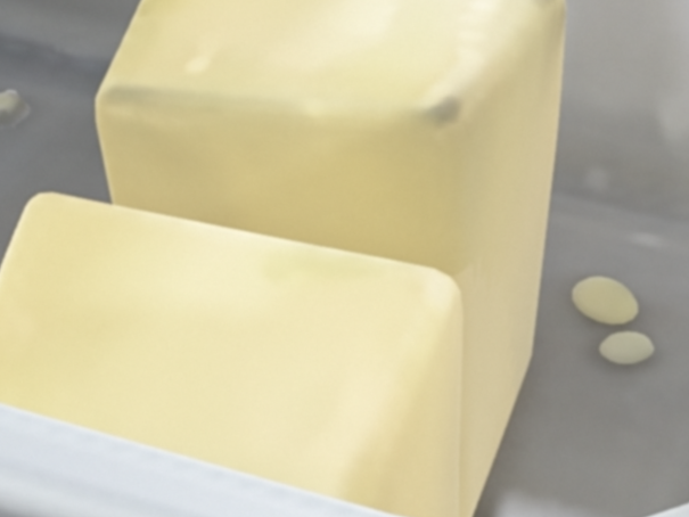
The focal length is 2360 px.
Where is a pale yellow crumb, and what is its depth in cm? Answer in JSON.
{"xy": [595, 304], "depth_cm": 49.5}
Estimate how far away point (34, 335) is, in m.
0.34
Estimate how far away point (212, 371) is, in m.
0.33
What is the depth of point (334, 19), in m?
0.42
